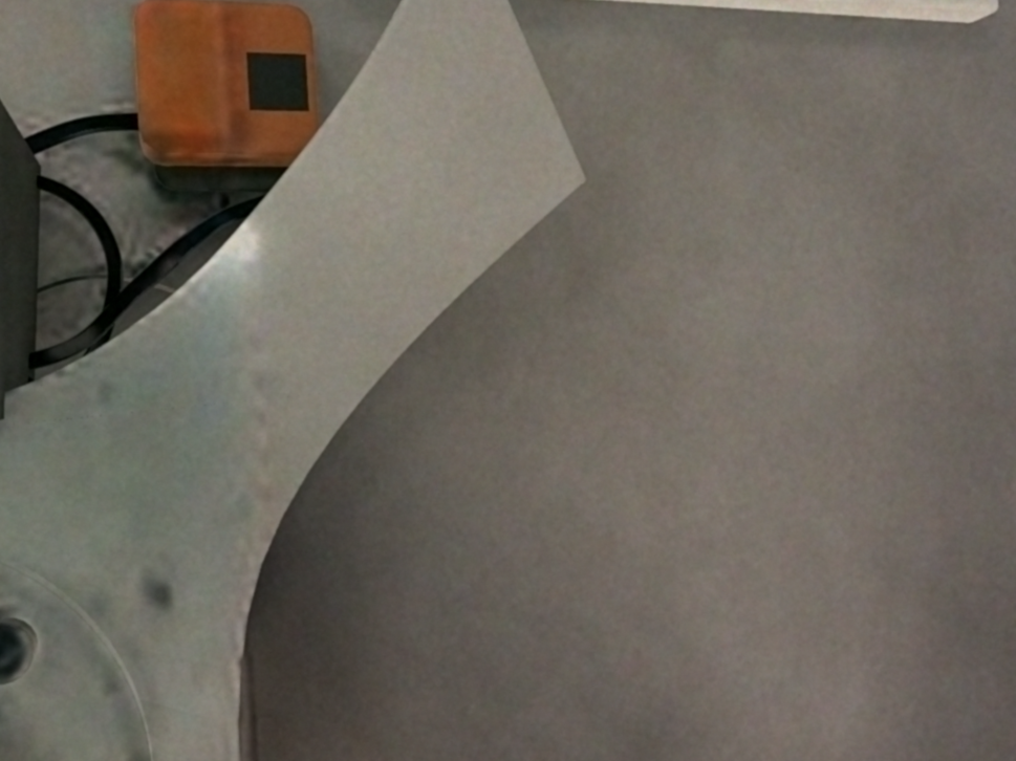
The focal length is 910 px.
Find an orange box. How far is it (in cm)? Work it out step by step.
Location: (253, 124)
Edges: (225, 0), (225, 191)
Size in the image = 191 - 0 = 191 px
Real size: about 11.0 cm
Depth = focal length * real size / size in the image = 910 * 11.0 / 191 = 52.4 cm
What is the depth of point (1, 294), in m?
0.41
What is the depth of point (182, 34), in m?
0.51
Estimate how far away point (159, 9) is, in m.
0.51
